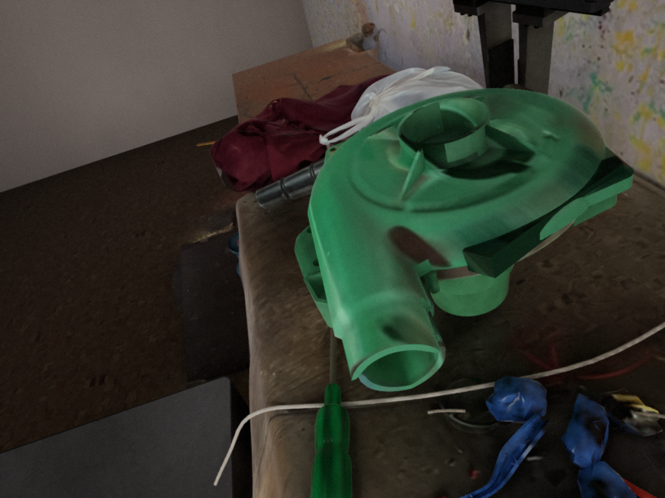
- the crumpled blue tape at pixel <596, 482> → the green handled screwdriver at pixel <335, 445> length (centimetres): 12.7
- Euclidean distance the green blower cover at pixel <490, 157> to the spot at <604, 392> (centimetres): 14.6
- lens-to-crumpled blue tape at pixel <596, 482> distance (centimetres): 20.3
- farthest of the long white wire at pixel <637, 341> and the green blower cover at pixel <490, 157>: long white wire
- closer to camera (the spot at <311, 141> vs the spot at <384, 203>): spot at <384, 203>
